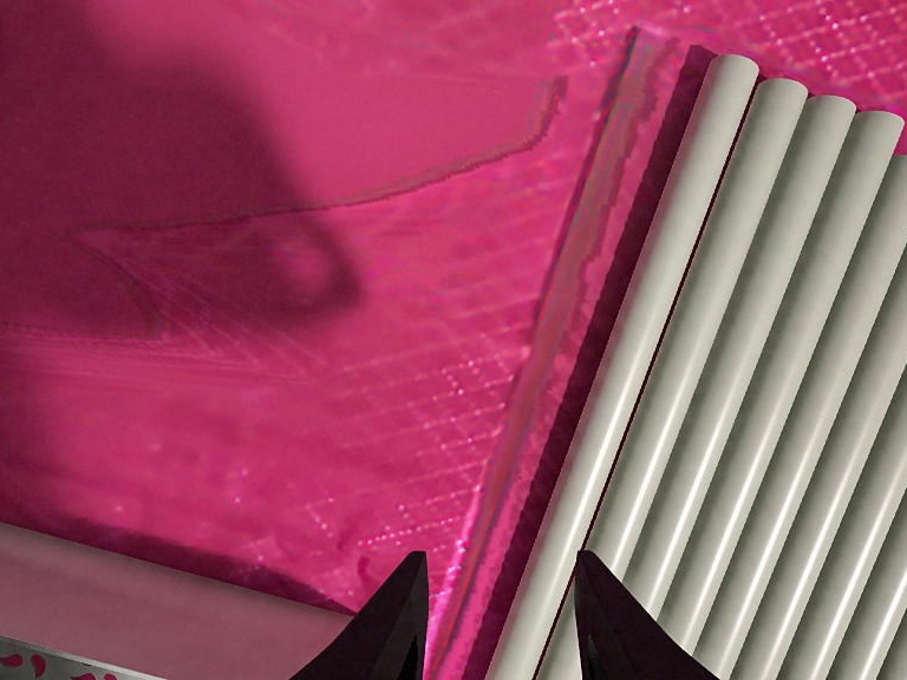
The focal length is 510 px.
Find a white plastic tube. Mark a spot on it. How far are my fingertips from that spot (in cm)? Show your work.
Where the fingertips would meet: pixel (501, 575), depth ~ 10.4 cm
White plastic tube: pixel (692, 171), depth ~ 18.5 cm
Forward = object depth - fingertip depth = 18.5 - 10.4 = 8.1 cm
Right of the fingertips ~ 7.0 cm
Down from the fingertips ~ -10.8 cm
Straight-line distance = sqrt(forward**2 + right**2 + down**2) = sqrt(8.1**2 + 7.0**2 + (-10.8)**2) = 15.2 cm
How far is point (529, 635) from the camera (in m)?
0.20
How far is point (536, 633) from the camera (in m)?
0.20
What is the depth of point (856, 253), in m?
0.19
